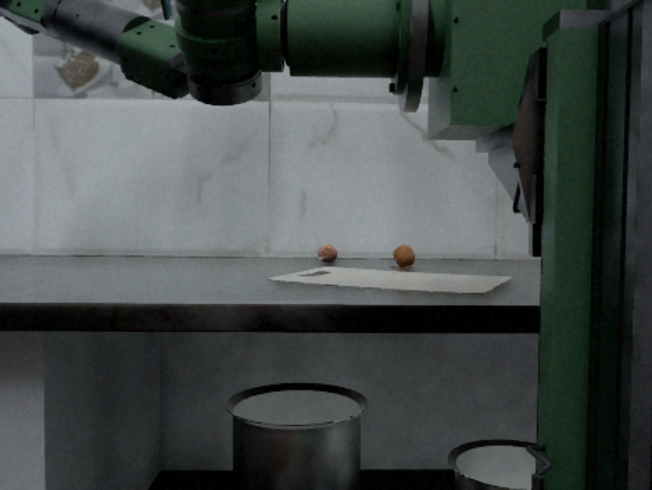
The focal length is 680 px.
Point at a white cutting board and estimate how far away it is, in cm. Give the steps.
Pixel: (469, 283)
Edge pixels: (288, 274), (497, 286)
Size in the image = sqrt((497 - 288)**2 + (286 - 274)**2) = 209 px
Real size ~ 30.9 cm
Distance = focal length * real size / size in the image = 680 * 30.9 / 209 = 100.5 cm
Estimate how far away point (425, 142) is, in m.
1.340
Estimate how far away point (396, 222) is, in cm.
134.7
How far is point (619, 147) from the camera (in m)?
0.497
